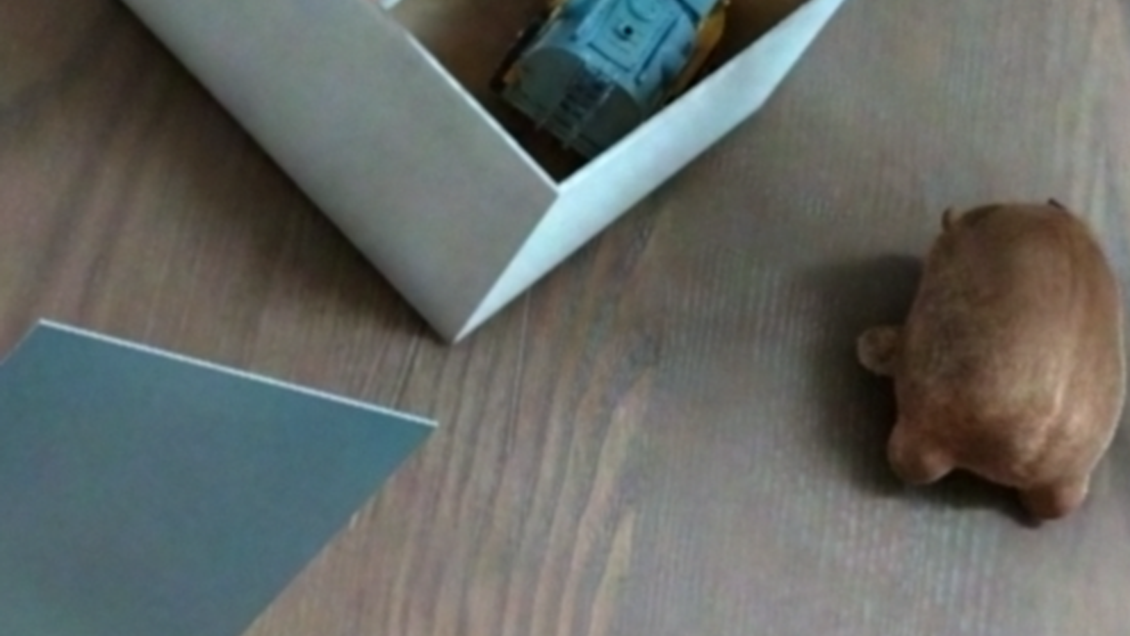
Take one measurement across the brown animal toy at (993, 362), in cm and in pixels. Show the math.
Physical size ≈ 10.0 cm
Edges: (961, 471), (1041, 202)
Size in pixels = √((1041 - 961)² + (471 - 202)²) = 281 px
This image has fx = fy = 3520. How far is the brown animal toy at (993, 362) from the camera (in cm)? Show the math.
Depth = focal length · physical size / size in pixels = 3520 · 10.0 / 281 = 125.3 cm
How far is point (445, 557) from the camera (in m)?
1.171
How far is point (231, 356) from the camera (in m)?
1.182
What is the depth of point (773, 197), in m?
1.321
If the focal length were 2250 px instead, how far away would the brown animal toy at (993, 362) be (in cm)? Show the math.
Depth = focal length · physical size / size in pixels = 2250 · 10.0 / 281 = 80.1 cm
